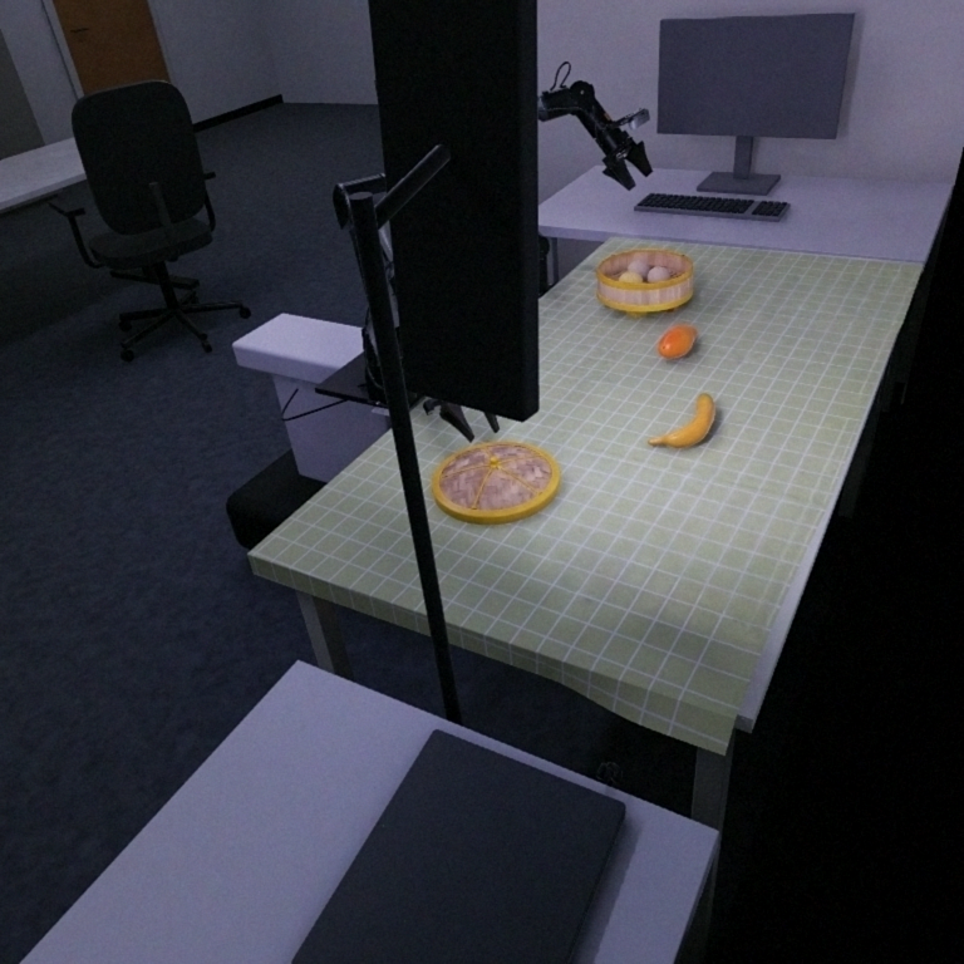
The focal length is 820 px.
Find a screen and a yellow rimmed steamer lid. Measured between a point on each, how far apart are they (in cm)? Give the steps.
Screen: at (762, 98), depth ≈ 240.6 cm
Yellow rimmed steamer lid: at (468, 475), depth ≈ 138.6 cm
Gap in the image plane ≈ 139.9 cm
Depth gap = 240.6 - 138.6 = 102.0 cm
Distance = √(gap in the image plane² + depth gap²) = √(139.9² + 102.0²) = 173.1 cm
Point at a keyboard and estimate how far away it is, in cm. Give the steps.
Position in the image: (697, 205)
Edge pixels: (639, 202), (785, 212)
Span in pixels = √((785 - 639)² + (212 - 202)²) = 146 px
Physical span ≈ 42.5 cm
Depth = focal length × physical span / span in pixels = 820 × 42.5 / 146 = 238.7 cm
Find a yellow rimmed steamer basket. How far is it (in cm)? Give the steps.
Position in the image: (683, 288)
Edge pixels: (597, 279), (692, 279)
Span in pixels = 692 - 597 = 95 px
Physical span ≈ 21.2 cm
Depth = focal length × physical span / span in pixels = 820 × 21.2 / 95 = 183.0 cm
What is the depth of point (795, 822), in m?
1.652
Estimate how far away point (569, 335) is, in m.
1.845
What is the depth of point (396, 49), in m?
0.818
